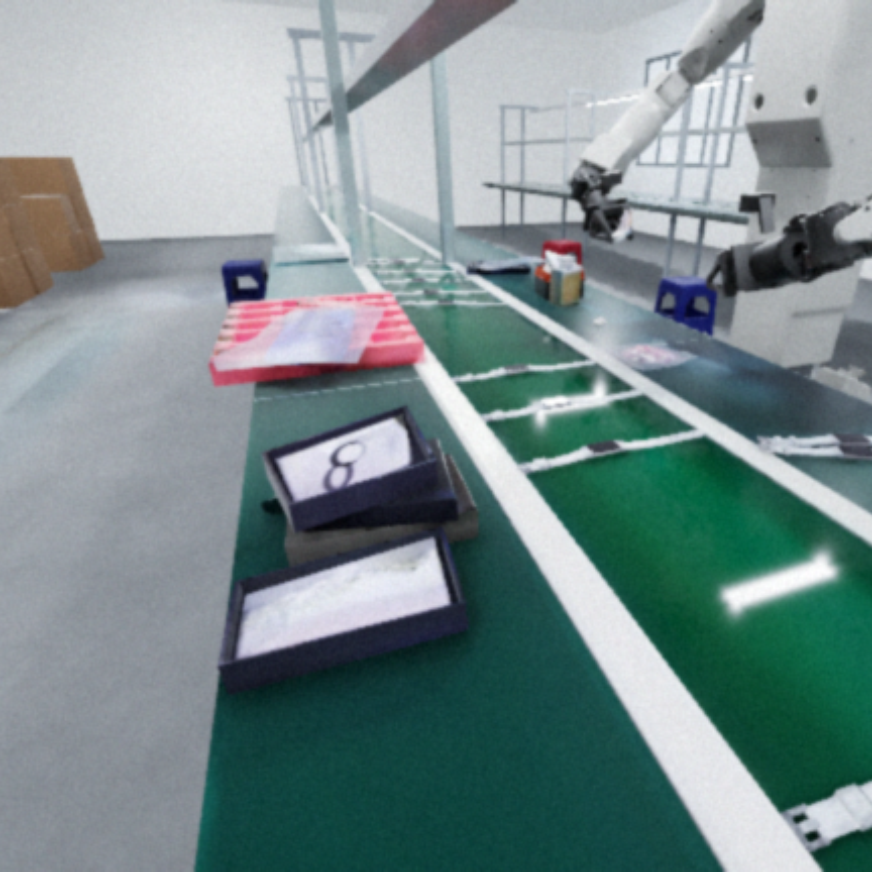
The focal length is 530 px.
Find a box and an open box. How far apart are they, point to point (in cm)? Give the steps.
Box: at (376, 455), depth ≈ 51.7 cm
Open box: at (315, 598), depth ≈ 43.1 cm
Difference in the image plane ≈ 11.6 cm
Depth difference = 51.7 − 43.1 = 8.6 cm
Straight-line distance = √(difference in the image plane² + depth difference²) = √(11.6² + 8.6²) = 14.4 cm
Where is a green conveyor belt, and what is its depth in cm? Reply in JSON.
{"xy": [832, 683], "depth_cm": 38.9}
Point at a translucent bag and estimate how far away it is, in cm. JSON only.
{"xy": [291, 330], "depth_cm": 98.0}
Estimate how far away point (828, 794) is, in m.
0.321
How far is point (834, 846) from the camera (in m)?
0.296
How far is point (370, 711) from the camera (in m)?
0.367
